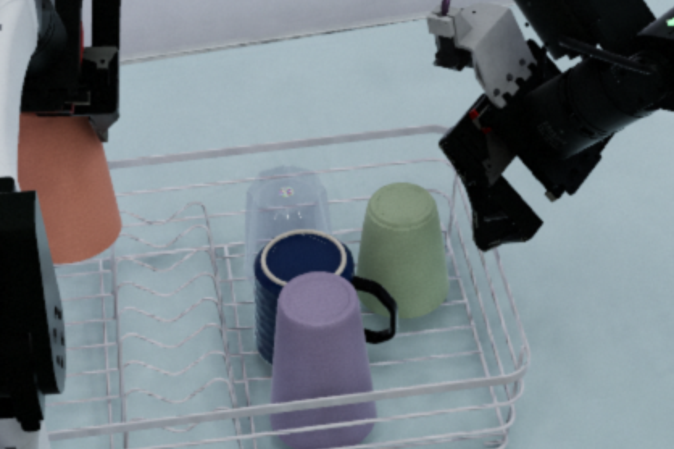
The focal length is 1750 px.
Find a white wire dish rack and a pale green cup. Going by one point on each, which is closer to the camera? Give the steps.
White wire dish rack: at (336, 399), depth: about 129.3 cm
Pale green cup: at (391, 218), depth: about 144.3 cm
Compare the depths: 129.3 < 144.3
Closer: white wire dish rack
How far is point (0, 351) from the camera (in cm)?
94.7
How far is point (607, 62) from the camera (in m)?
1.226
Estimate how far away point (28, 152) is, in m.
1.303
